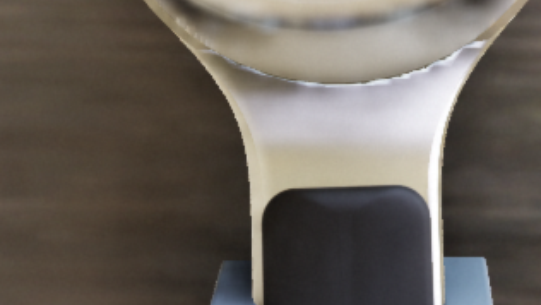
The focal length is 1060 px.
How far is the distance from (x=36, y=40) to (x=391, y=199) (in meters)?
0.081

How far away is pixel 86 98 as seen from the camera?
197 millimetres

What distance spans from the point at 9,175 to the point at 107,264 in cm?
2.4

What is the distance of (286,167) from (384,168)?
0.014 m

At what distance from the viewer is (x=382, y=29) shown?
0.421ft

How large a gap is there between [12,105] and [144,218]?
0.032m

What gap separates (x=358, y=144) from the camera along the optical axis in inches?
5.99

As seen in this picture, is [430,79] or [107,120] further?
[107,120]

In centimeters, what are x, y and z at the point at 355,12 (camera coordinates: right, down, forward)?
(1.0, -1.6, 12.4)

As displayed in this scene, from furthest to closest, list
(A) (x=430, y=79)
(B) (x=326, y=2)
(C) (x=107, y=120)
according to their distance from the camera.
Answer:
(C) (x=107, y=120), (A) (x=430, y=79), (B) (x=326, y=2)

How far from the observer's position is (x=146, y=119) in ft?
0.645

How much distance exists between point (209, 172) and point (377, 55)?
0.209ft

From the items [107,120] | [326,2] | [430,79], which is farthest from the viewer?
[107,120]

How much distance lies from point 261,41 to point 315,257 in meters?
0.032

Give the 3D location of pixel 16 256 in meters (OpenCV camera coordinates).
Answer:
(-0.047, 0.019, 0.203)

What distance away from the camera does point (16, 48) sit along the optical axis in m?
0.197

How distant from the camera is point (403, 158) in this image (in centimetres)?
15.1

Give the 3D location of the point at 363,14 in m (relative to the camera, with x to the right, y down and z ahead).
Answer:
(0.011, -0.016, 0.124)

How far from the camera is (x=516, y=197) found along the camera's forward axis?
0.629ft

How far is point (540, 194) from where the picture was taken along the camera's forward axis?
0.191 meters

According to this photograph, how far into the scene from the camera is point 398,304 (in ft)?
0.484

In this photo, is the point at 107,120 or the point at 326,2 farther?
the point at 107,120
